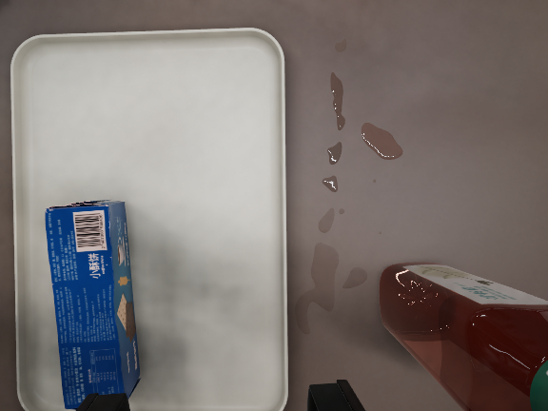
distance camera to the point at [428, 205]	0.393 meters
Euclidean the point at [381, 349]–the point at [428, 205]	0.147 meters
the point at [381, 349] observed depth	0.393 meters
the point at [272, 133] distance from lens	0.382 meters
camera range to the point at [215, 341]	0.384 meters
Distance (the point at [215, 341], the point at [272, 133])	0.210 meters
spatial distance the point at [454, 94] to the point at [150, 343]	0.381 meters
